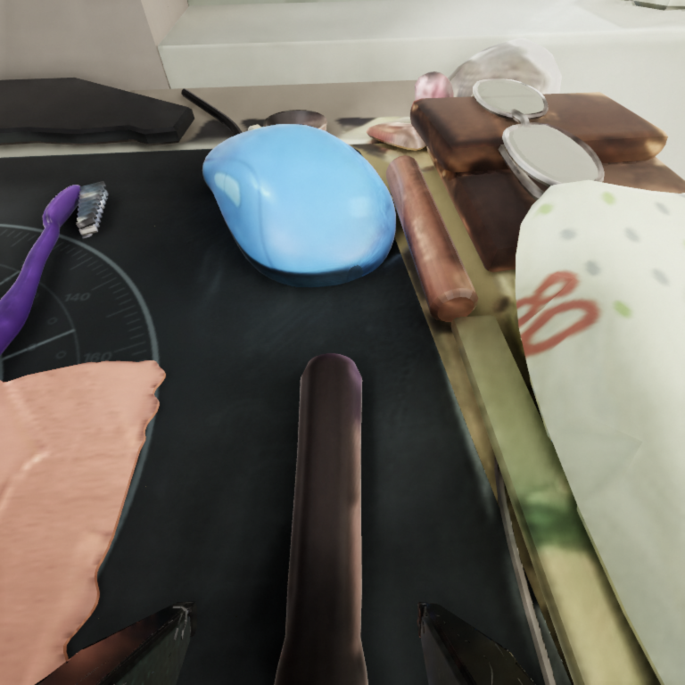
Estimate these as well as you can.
> Would you say the blue mouse at (315, 218) is less than 5 cm from the gripper's fingertips? Reply YES or NO.
NO
> Aligning with the dark maroon cylinder at (333, 417). Lateral correction? Vertical correction, in cm? Round it. Answer in a sentence.
For the TCP to aim directly at the dark maroon cylinder at (333, 417), the required in-plane correction is 0 cm right and 3 cm up.
> sideways offset the glasses at (524, 144) vs gripper
Report lengths in cm. Round it. Answer in a sentence.
Lining my fingers up with the glasses at (524, 144) takes a sideways move of 9 cm right.
> I need the approach-axis distance from the fingertips to the glasses at (524, 144). Report lengths in cm. Round it. Answer in a sentence.
The forward distance from the fingertips along the gripper's pointing direction to the glasses at (524, 144) is 10 cm.
> Side offset from my fingertips to the point at (229, 278), in cm? Round it. Answer in a sentence.
The lateral shift required before the jaws line up with the point at (229, 278) is 4 cm left.
> Gripper tips nearest to the reddish-brown cylinder at (400, 185) or the point at (22, 471)? Answer in a sentence.
Weighing the reddish-brown cylinder at (400, 185) against the point at (22, 471), the one closer to the hand is the point at (22, 471).
